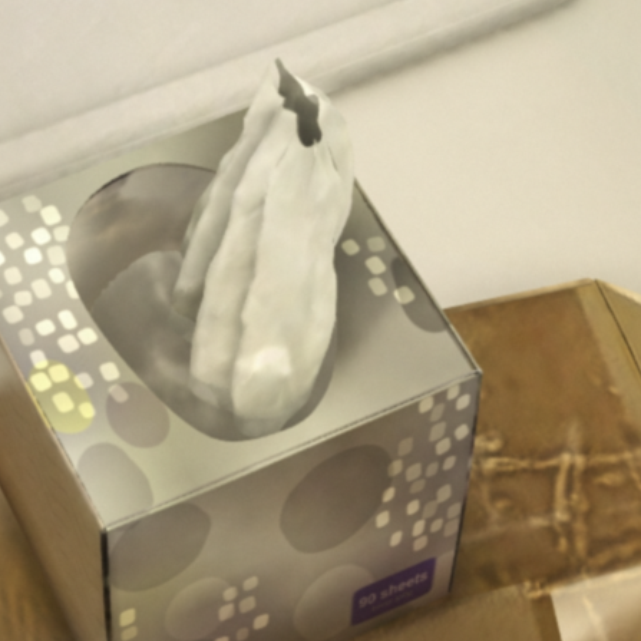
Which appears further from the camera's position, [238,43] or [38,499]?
[238,43]

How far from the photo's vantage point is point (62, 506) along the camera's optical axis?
0.654 meters

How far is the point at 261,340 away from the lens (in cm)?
63.1

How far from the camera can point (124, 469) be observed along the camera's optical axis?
0.625m

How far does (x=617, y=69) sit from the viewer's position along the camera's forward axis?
0.943 metres

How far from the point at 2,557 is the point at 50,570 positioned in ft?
0.106

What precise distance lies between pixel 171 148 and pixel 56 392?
3.49 inches

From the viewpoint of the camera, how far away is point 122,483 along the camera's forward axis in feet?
2.044

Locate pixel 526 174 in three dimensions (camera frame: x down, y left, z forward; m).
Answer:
(-0.056, -0.079, 0.912)

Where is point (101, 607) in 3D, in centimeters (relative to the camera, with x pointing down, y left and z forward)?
(7.9, 6.1, 66.0)

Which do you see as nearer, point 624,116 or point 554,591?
point 554,591

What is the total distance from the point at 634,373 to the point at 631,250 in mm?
101

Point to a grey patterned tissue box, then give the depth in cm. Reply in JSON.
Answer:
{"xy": [254, 300], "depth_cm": 63.2}

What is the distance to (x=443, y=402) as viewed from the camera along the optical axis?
2.134 ft

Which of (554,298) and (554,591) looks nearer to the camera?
(554,591)

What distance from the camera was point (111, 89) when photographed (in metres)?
0.918

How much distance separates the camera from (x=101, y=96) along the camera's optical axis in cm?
91.6

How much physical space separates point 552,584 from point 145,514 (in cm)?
18.3
